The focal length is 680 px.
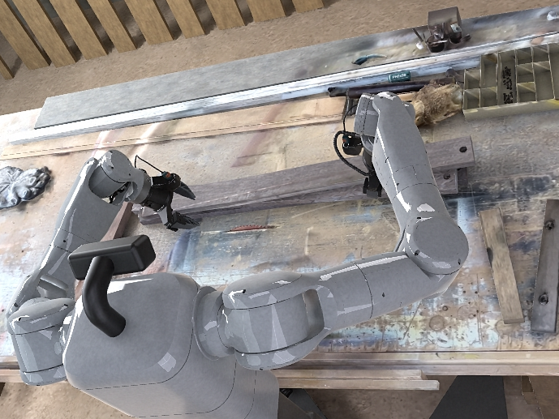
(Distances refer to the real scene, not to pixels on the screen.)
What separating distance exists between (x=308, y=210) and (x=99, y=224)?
1.652 ft

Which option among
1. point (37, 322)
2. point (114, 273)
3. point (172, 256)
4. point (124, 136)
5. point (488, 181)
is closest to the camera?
point (114, 273)

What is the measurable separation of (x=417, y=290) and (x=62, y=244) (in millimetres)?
769

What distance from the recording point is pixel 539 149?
1.495 meters

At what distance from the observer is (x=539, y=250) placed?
1.370m

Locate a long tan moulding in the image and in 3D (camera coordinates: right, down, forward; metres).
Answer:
(190,129), at (-0.261, -0.235, 1.998)

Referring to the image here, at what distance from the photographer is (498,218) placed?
142.1cm

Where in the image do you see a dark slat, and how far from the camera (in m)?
(541, 321), 1.282 m

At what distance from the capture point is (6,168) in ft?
7.317

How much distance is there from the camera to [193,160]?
193.4 centimetres

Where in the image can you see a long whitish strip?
(333,80)

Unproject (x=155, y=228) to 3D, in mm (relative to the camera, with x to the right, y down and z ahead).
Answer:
(-337, 51, 1851)

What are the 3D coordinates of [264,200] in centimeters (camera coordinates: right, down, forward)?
(-3.6, -2.2, 168.7)

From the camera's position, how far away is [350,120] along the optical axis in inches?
69.68

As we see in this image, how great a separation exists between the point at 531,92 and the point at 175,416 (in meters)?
1.086

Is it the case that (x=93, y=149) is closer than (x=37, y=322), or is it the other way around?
(x=37, y=322)

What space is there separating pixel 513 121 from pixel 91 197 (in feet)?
3.148

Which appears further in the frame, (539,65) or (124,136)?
(124,136)

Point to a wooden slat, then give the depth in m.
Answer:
[510, 304], 1.313 m

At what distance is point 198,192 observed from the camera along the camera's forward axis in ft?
5.821

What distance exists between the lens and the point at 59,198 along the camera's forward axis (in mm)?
2088

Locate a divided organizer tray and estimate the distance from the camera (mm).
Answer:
(533, 74), 1558 mm
